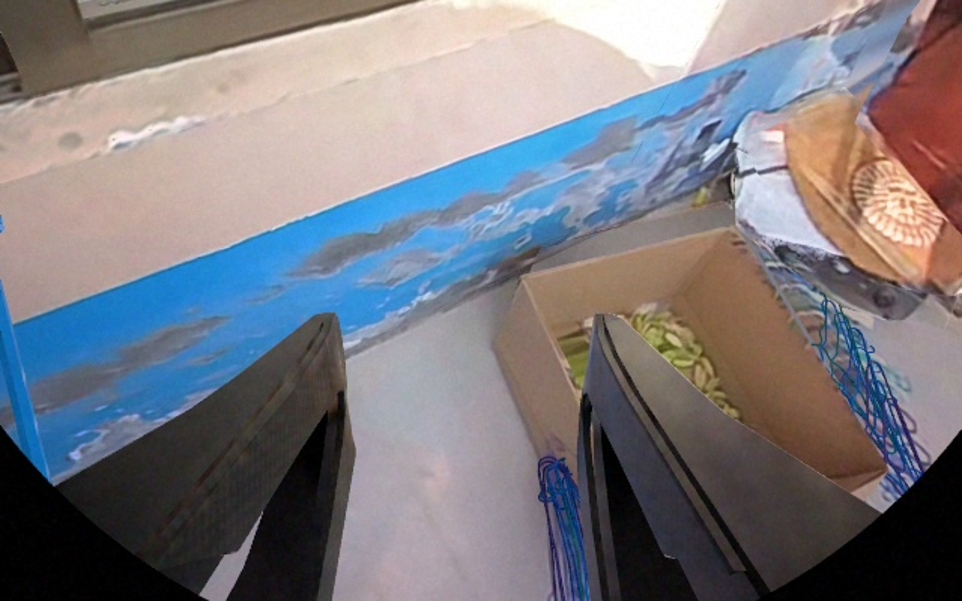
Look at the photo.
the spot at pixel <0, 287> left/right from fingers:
166 millimeters left.
